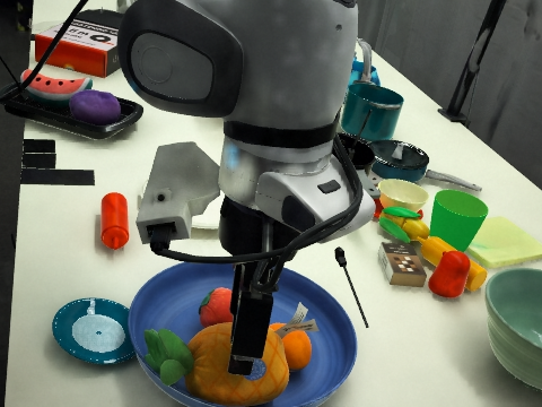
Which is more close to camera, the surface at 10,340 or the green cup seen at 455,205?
the surface at 10,340

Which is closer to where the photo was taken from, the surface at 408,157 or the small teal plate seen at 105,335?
the small teal plate seen at 105,335

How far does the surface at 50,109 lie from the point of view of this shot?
47.4in

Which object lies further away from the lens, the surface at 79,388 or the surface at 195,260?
the surface at 79,388

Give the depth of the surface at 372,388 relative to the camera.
28.7in

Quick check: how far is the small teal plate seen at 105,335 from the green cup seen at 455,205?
22.0in

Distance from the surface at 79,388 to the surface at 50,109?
26.8in

